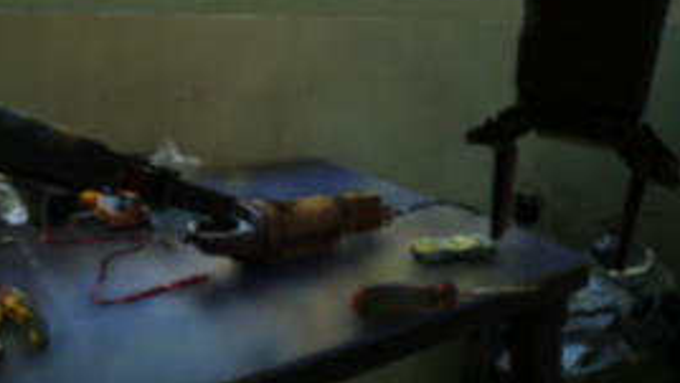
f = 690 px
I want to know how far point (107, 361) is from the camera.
26.6 inches
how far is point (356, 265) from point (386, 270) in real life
1.7 inches
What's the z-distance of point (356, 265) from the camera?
34.4 inches
